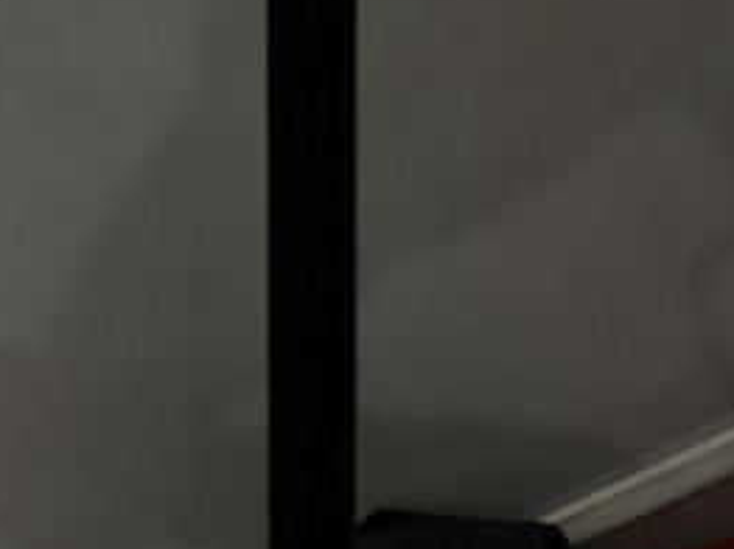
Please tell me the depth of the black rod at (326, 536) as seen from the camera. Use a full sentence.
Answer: From where the picture was taken, the black rod at (326, 536) is about 0.128m away.
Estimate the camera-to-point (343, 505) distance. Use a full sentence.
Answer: Point (343, 505) sits 0.129m from the camera.
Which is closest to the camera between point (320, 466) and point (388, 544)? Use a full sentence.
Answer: The nearer to the camera, of point (320, 466) and point (388, 544), is point (320, 466).
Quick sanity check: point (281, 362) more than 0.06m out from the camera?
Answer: Yep.
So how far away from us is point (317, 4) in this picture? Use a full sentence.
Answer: From where the picture was taken, point (317, 4) is about 0.130m away.
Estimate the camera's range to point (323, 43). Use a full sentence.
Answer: The estimated depth of point (323, 43) from the camera is 0.130m.
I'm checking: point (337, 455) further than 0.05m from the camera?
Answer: Yep.
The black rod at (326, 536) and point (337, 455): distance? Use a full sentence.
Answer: From the black rod at (326, 536) to point (337, 455) it is 0.009m.
